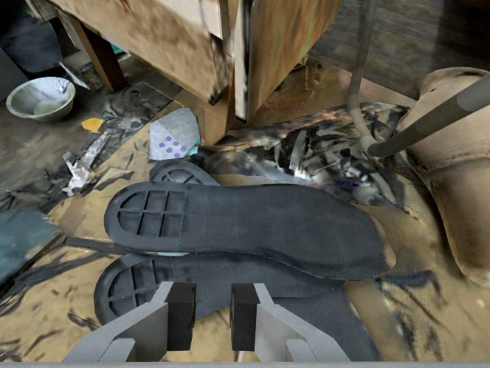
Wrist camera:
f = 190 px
**Question:** For alignment with the white bowl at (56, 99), what lateral step should the arm take in millimetres?
**Answer:** The sideways correction needed to align the end effector with the white bowl is 242 millimeters left.

**Question:** Fingertips: closer than 90 millimeters to the purple dotted scrap at (167, 142)?
**Answer:** No

**Question:** right of the claw: the dark grey shoe sole at (147, 208)?
**Answer:** No

**Question:** Are my fingertips within 300 millimeters of the torn wrapper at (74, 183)?
**Answer:** Yes

**Question:** I need the distance from the fingertips to the grey hose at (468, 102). Use millimetres.
**Answer:** The Euclidean distance from the gripper fingertips to the grey hose is 201 millimeters.

**Question:** What's the lateral misalignment of the spot at pixel (56, 315) relative to the jaws in millimetres?
**Answer:** The lateral shift required before the jaws line up with the spot at pixel (56, 315) is 143 millimeters left.

**Question:** Measure the sideways offset of the spot at pixel (124, 210) from the jaws. Use millimetres.
**Answer:** Taken left-right from the claw, the spot at pixel (124, 210) is located 84 millimeters left.

